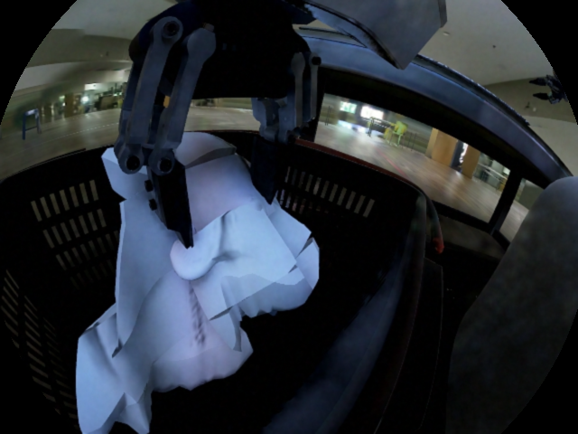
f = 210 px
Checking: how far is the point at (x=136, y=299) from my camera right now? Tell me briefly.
7.5 centimeters from the camera.
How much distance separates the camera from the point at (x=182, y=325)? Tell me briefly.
11.3 centimeters.
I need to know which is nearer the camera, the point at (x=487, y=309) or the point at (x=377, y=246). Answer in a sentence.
The point at (x=487, y=309) is nearer.
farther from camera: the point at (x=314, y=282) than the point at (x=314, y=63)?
yes
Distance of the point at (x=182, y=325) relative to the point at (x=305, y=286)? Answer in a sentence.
The distance is about 8.7 centimeters.
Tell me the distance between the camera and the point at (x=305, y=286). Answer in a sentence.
The point at (x=305, y=286) sits about 12.9 centimeters away.
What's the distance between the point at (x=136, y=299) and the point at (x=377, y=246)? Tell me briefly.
approx 21.2 centimeters
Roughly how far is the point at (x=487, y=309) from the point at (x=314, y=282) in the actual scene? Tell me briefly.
Around 15.0 centimeters.
